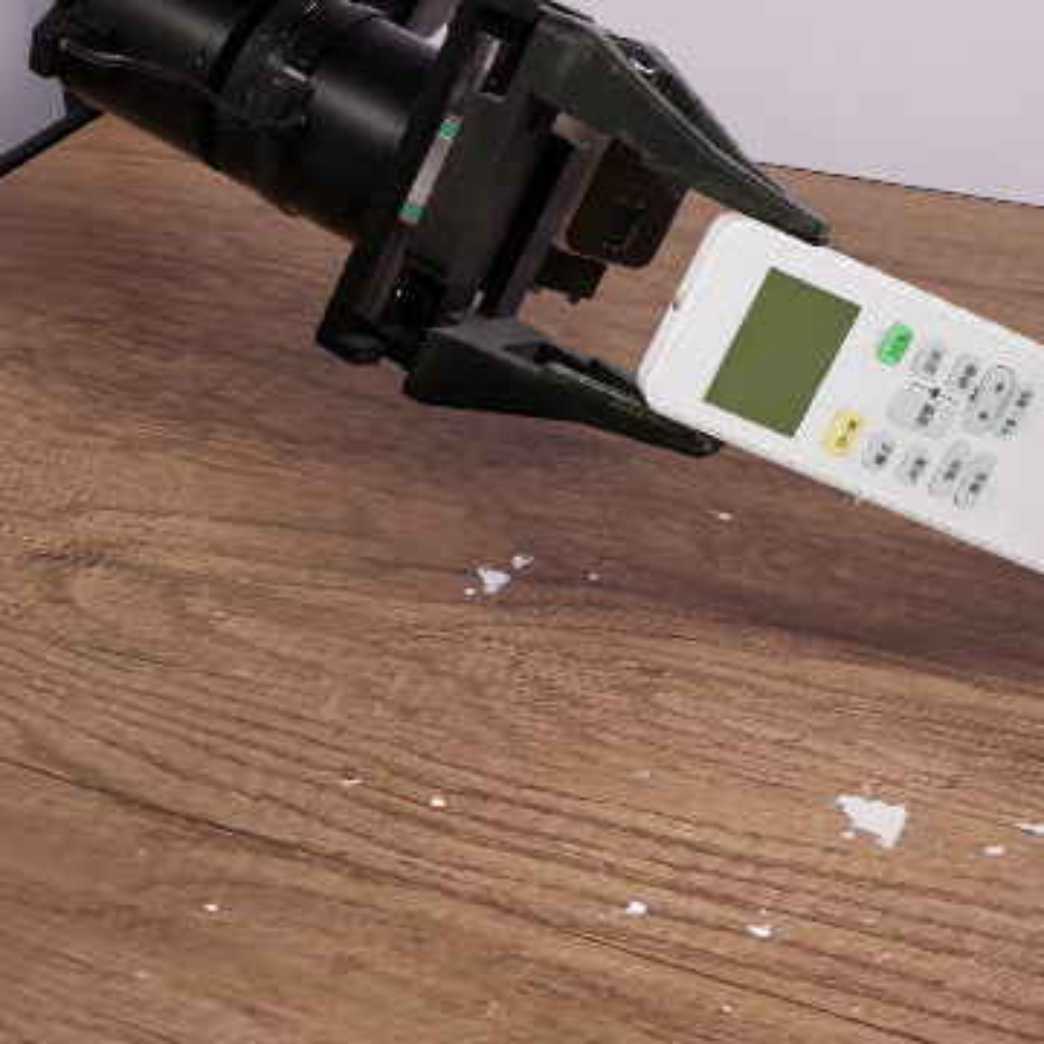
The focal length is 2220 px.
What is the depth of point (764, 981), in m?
0.561
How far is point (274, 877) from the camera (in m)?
0.595
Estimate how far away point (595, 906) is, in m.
0.585
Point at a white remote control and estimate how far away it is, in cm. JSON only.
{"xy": [827, 361], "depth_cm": 56.0}
